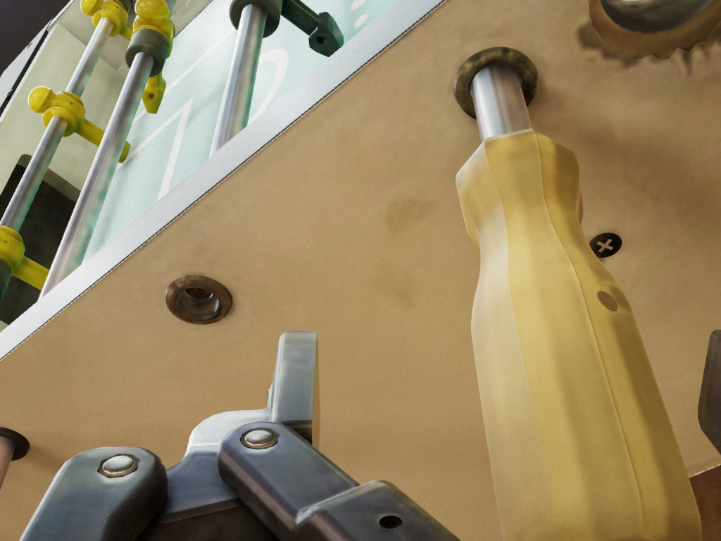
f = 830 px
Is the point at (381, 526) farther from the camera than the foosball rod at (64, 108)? no
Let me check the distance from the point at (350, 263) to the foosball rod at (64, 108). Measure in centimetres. about 56.6 centimetres
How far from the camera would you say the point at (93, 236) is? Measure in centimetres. about 77.8 centimetres
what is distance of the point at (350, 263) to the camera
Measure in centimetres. about 32.8 centimetres
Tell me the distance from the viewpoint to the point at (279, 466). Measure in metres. about 0.108 metres
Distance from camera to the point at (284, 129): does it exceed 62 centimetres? no
